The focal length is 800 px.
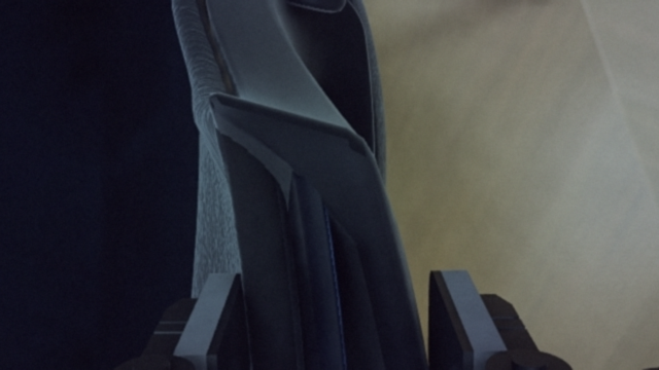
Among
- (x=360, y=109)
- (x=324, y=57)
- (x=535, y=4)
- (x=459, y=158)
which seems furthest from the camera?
(x=459, y=158)

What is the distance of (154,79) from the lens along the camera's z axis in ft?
1.611

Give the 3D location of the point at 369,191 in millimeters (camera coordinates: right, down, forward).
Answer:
(6, 1, 126)

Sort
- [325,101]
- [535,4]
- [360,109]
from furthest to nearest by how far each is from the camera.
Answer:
[535,4]
[360,109]
[325,101]

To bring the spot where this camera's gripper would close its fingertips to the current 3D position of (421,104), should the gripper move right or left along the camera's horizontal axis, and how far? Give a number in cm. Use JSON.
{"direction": "right", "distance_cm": 10.7}

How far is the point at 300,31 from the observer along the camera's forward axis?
34.6 cm

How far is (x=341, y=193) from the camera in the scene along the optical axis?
12.7cm

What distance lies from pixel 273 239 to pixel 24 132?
0.425 metres

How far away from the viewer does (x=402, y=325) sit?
0.131 metres

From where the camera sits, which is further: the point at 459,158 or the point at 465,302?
the point at 459,158

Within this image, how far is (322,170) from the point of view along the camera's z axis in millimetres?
126

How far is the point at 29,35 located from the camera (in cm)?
50.3

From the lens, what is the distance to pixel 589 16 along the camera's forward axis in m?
0.873

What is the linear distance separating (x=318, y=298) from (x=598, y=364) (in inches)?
36.22

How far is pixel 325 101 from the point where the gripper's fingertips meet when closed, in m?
0.066

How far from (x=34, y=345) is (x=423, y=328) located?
1.842 feet

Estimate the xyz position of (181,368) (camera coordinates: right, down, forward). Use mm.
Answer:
(-21, 26, 113)

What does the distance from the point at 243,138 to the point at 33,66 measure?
41.9 cm

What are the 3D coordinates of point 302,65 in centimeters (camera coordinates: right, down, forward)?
(-0.8, -3.4, 22.8)

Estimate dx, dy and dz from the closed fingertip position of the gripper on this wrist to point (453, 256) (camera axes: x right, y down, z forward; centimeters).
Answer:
(15.0, 6.0, 82.3)

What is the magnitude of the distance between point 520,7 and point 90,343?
595 mm

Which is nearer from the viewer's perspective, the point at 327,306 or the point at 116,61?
the point at 327,306

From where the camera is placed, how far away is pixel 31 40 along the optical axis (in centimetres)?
50.3

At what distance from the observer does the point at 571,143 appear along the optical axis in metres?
0.911

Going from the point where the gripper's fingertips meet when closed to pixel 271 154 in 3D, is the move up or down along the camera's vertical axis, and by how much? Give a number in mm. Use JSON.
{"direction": "up", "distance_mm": 33}

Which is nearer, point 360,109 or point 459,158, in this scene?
point 360,109
